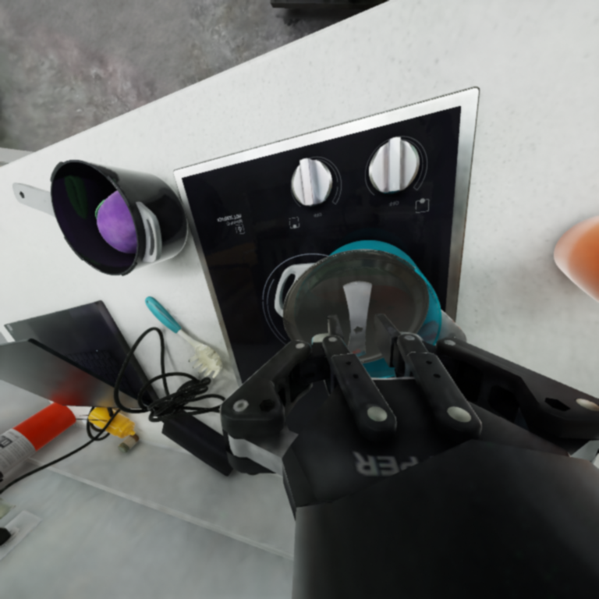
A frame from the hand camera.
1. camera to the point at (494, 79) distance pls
Around 170 mm.
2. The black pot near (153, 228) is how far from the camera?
The camera is 224 mm from the black pot near (153, 228).
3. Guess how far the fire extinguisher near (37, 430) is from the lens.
Roughly 576 mm.
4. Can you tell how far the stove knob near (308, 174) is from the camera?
208 mm or so.
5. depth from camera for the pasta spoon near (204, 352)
The camera is 378 mm from the pasta spoon near (204, 352).
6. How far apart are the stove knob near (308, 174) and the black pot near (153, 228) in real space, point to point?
Somewhere around 158 mm.
